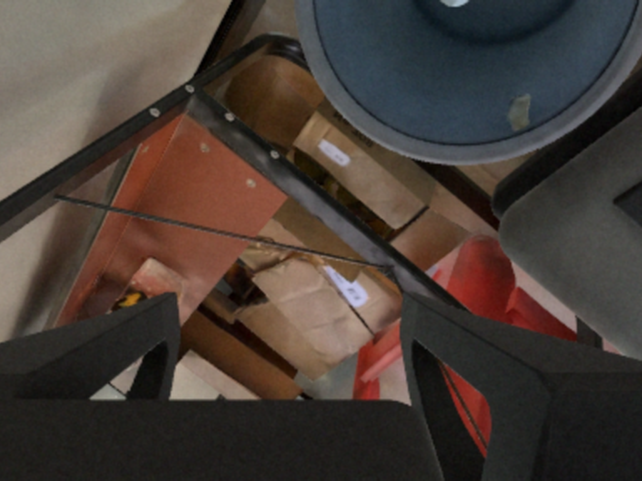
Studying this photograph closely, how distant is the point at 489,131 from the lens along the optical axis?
505 millimetres

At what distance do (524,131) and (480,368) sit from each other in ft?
1.397

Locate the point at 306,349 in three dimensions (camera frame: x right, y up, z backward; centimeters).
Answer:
(-2.6, -19.9, -98.7)

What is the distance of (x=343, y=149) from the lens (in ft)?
2.502

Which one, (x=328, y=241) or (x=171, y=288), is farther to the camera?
(x=328, y=241)

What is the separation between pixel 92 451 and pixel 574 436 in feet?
0.198

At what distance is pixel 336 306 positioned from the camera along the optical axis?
89.0cm

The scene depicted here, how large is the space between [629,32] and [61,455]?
460mm

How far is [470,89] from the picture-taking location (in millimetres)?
593

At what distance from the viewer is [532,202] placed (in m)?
0.614

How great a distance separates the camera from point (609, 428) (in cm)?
7.3

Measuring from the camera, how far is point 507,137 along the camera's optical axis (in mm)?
483

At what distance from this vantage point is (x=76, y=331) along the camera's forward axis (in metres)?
0.094

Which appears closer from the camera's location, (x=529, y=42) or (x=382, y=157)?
(x=529, y=42)

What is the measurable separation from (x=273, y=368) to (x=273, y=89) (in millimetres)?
521

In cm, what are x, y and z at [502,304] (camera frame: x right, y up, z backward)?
(25.3, -9.0, -77.3)

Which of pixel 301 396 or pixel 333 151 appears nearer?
pixel 333 151
